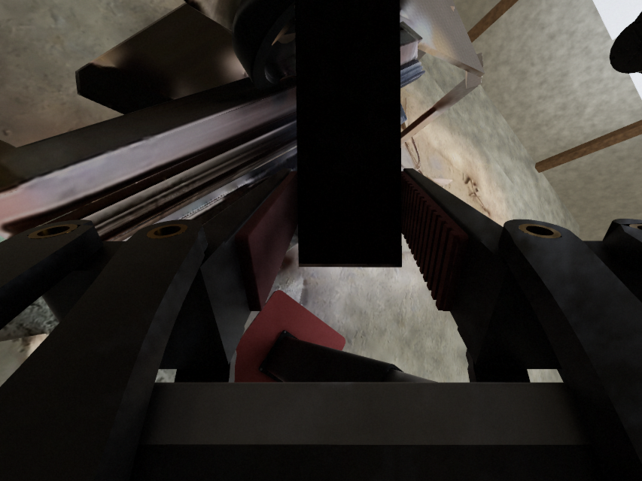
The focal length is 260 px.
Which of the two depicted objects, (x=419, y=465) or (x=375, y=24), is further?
(x=375, y=24)

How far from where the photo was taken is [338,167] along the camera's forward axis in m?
0.112

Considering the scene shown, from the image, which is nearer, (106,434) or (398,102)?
(106,434)

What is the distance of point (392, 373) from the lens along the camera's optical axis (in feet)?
1.858

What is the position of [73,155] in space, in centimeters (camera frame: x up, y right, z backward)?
(4.6, -13.3, -15.4)

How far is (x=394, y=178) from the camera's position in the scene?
0.349 feet

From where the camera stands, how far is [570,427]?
1.9cm

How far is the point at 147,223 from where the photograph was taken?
18.3 centimetres

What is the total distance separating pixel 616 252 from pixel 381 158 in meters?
0.081

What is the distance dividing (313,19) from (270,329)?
122.7 cm

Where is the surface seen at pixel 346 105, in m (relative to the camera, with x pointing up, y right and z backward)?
(0.058, 0.012, -0.110)

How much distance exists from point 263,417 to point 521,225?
0.049 meters

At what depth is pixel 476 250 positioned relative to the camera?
0.050 metres

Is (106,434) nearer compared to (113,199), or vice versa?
(106,434)

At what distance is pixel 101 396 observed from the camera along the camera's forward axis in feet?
0.066

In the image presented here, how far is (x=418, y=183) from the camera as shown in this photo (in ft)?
0.301
